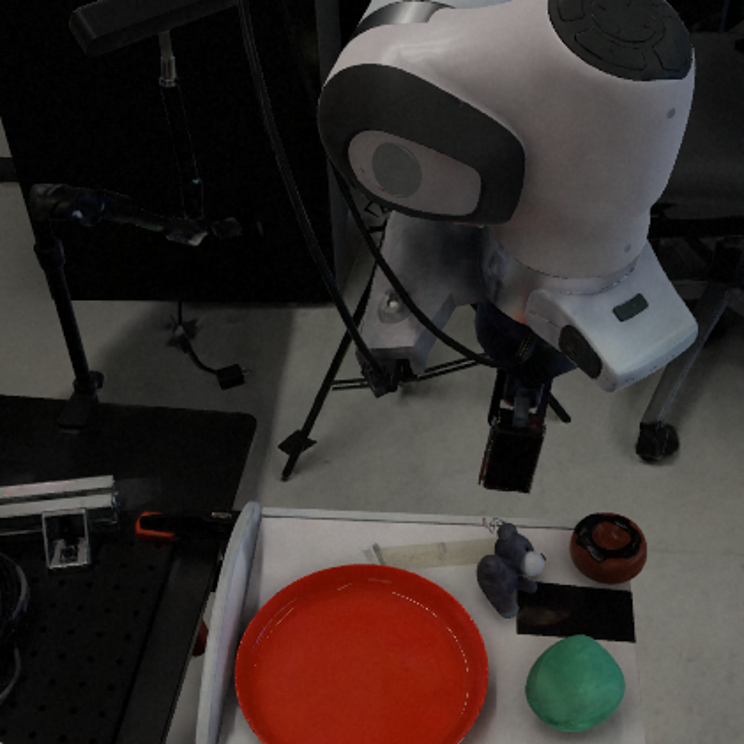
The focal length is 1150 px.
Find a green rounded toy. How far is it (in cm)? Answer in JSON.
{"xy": [580, 665], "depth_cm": 77.9}
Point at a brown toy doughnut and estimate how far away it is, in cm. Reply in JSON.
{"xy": [596, 538], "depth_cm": 90.2}
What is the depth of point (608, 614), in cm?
88.0
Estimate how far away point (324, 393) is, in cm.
205.7
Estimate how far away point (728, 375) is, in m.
2.265
